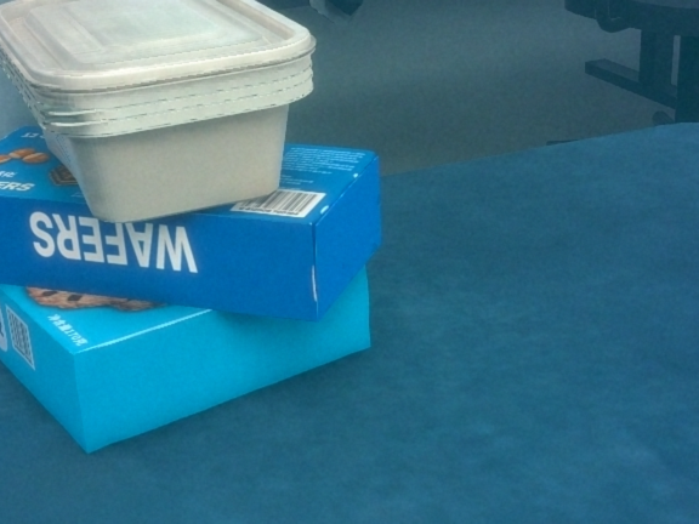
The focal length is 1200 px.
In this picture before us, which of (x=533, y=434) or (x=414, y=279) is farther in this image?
(x=414, y=279)

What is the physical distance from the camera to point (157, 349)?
0.538 metres

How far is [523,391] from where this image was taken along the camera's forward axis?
569 millimetres

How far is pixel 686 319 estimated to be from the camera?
0.628m

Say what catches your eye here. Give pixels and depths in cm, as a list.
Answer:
- beige container [238, 151]: 51.7 cm
- light blue cookie box [152, 382]: 54.2 cm

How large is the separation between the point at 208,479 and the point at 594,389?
18.7 cm

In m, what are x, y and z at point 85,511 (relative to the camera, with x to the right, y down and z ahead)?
(-0.110, 0.104, 0.497)

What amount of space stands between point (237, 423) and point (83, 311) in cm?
8.8

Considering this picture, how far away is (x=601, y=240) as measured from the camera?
72.6 cm

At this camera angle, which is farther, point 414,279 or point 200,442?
point 414,279

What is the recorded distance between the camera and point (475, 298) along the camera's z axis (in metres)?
0.661

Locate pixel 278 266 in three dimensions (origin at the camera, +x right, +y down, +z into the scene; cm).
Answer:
(-3.1, 0.2, 52.6)

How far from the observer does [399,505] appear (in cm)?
49.1

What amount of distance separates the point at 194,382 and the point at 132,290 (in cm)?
5.2

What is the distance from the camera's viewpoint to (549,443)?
0.528m

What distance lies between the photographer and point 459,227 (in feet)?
2.475

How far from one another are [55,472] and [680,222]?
1.369 feet

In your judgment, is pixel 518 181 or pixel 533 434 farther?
pixel 518 181
